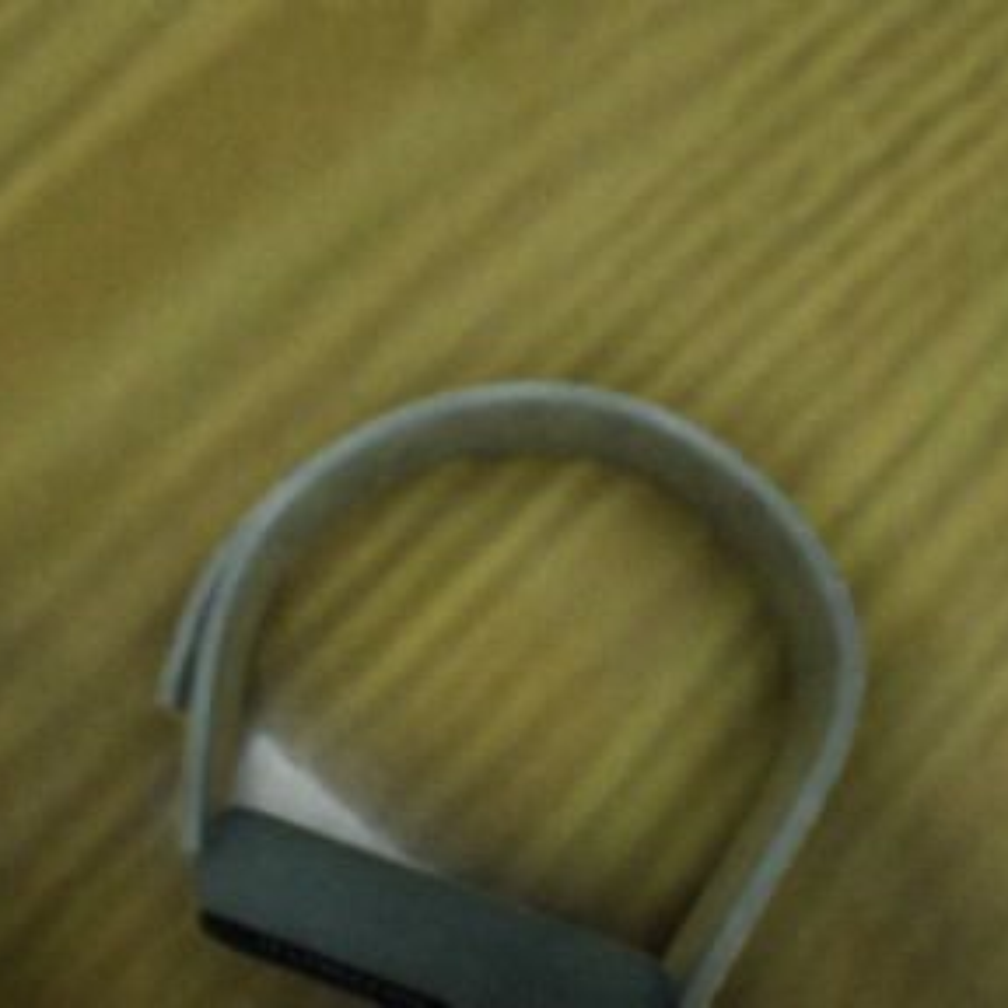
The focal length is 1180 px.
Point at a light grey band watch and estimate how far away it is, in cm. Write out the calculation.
Location: (327, 918)
Edges: (158, 694), (860, 694)
Apparent span = 860 - 158 = 702 px
True span: about 6.9 cm
Depth = focal length * true span / apparent span = 1180 * 6.9 / 702 = 11.6 cm
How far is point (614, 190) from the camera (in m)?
0.152
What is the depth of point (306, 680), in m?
0.133
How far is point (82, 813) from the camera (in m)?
0.129
